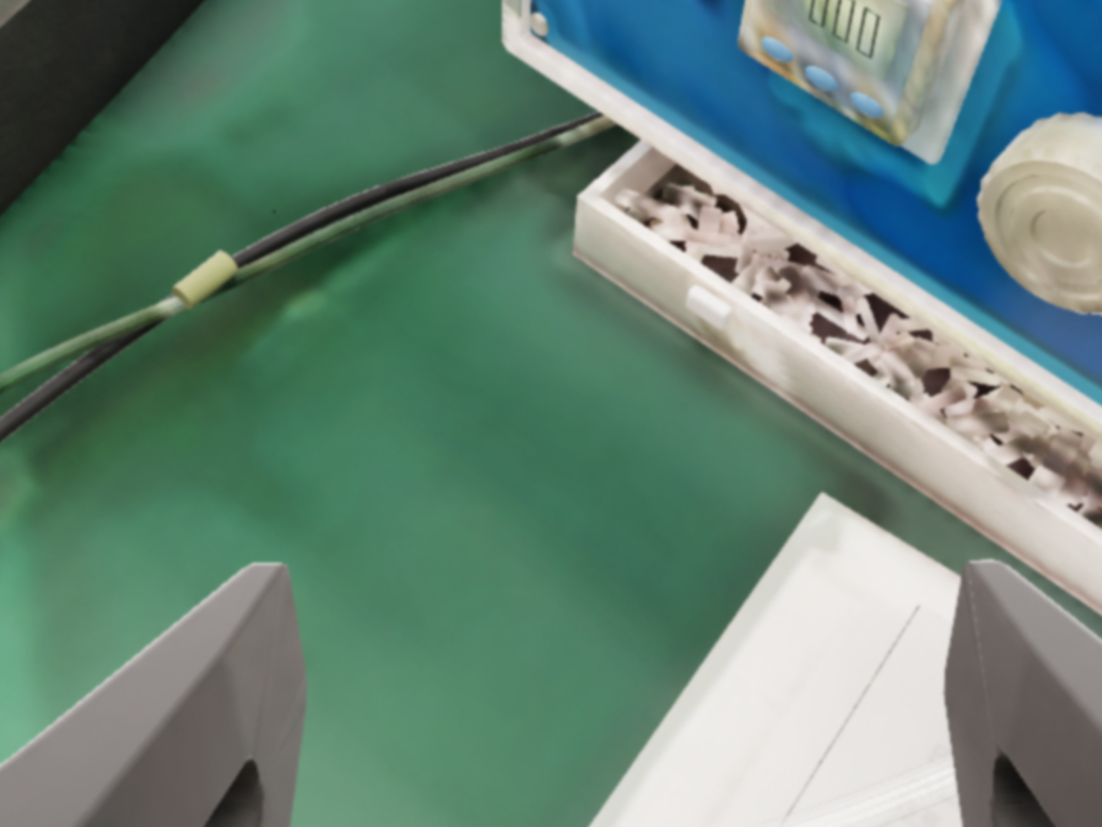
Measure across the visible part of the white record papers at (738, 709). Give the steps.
Actual size ≈ 2.5 cm
Edge pixels: (693, 678), (817, 765)
Size in the image = √((817 − 693)² + (765 − 678)²) = 151 px
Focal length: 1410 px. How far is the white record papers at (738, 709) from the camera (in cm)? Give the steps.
Distance = focal length × actual size / size in the image = 1410 × 2.5 / 151 = 23.3 cm
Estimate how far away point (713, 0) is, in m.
0.23
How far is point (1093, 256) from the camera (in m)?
0.17
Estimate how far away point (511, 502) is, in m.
0.25
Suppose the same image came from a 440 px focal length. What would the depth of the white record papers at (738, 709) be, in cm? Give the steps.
Distance = focal length × actual size / size in the image = 440 × 2.5 / 151 = 7.3 cm
